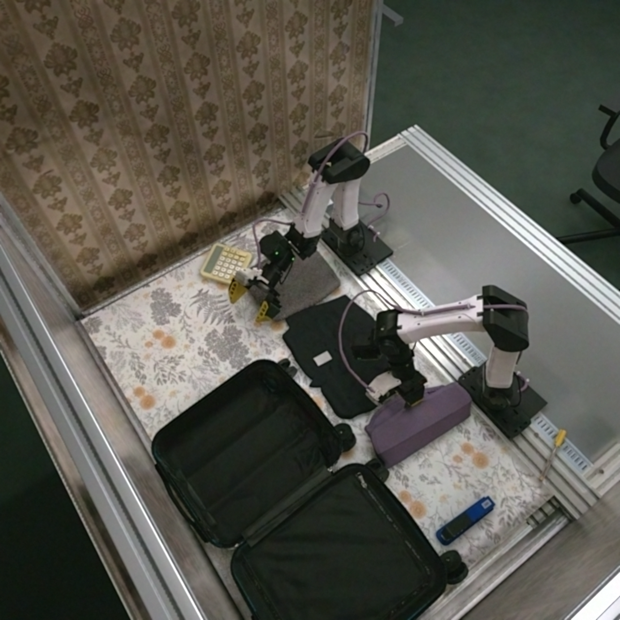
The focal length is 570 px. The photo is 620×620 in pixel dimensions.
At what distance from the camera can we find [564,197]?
2888 mm

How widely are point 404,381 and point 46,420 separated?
92.0 centimetres

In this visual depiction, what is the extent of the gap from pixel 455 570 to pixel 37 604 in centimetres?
150.5

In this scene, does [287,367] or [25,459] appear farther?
[25,459]

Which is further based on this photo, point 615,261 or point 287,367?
point 615,261

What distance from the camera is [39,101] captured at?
1171 millimetres

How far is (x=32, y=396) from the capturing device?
511 millimetres

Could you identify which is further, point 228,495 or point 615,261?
point 615,261

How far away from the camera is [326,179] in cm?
134.9

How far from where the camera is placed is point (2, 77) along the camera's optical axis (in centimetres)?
109.3

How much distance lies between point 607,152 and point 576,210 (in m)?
0.498

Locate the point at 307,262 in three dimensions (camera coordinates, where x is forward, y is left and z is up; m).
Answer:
(1.688, 0.006, 0.141)

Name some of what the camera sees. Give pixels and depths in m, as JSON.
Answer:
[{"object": "purple folded cloth", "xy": [432, 414], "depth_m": 1.379}, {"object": "yellow calculator", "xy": [215, 270], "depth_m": 1.688}]

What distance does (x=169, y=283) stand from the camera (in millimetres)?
1686

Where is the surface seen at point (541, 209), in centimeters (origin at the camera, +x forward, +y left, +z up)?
(284.7, -115.9, 50.0)

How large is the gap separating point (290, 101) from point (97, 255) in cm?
68.7

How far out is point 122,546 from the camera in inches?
16.72

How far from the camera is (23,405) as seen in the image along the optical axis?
2.323 meters
